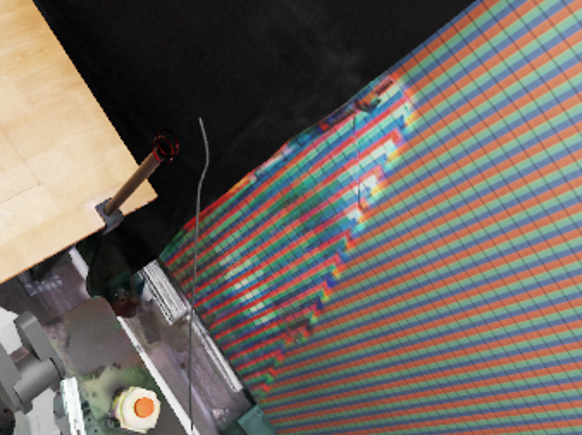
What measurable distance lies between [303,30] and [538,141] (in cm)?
44.8

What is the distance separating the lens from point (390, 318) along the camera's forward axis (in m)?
1.77

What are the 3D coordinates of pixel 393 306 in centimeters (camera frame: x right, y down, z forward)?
(22.7, 20.0, 174.1)

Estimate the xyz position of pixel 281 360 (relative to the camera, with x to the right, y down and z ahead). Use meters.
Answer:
(-0.029, 0.411, 2.226)

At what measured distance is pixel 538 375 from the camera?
1.53 metres

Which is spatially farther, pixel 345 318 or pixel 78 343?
pixel 345 318

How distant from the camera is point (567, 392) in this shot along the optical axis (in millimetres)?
1496

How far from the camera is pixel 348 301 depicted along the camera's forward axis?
6.085 feet

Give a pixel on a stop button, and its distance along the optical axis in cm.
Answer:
(143, 403), 150.5 cm

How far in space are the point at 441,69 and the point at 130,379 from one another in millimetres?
878

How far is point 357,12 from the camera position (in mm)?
1298

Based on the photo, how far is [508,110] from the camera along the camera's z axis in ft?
4.19

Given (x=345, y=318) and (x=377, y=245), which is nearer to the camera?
(x=377, y=245)

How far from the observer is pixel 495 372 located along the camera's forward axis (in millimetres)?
1610

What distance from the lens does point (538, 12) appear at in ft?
3.80

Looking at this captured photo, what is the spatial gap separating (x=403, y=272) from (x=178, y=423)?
0.57 metres

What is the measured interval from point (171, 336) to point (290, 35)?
142.3cm
